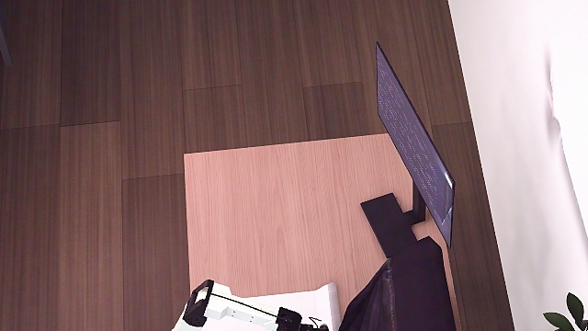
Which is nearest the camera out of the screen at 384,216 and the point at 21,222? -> The screen at 384,216
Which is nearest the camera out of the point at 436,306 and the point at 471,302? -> The point at 436,306
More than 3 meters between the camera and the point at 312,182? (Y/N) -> Y
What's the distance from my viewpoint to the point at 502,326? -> ~5.19 meters
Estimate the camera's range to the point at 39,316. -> ~5.33 meters
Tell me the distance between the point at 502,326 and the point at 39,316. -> ~1.64 meters
